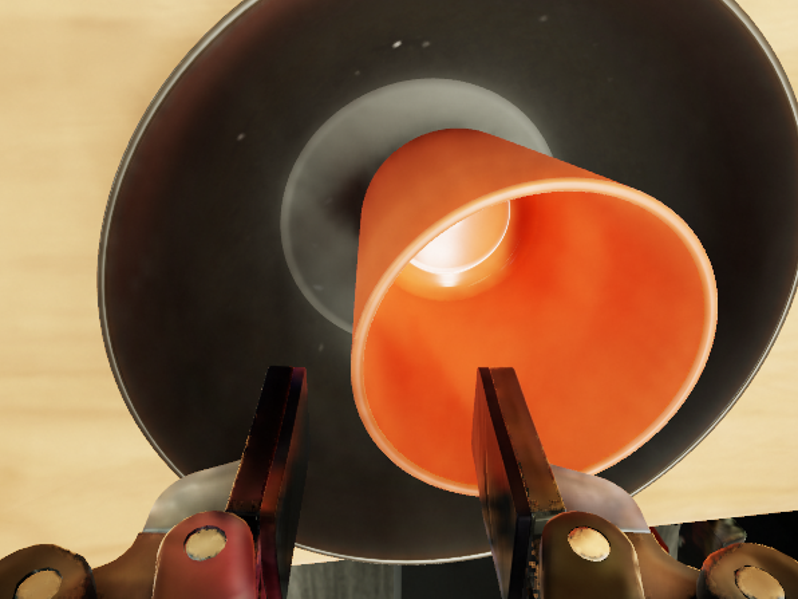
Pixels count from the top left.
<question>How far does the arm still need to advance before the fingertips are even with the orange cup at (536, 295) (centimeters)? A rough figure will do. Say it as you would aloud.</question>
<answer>seven centimetres</answer>
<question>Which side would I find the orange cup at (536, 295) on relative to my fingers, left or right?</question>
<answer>right</answer>
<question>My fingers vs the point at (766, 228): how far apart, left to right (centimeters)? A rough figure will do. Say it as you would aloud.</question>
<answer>right ten centimetres</answer>
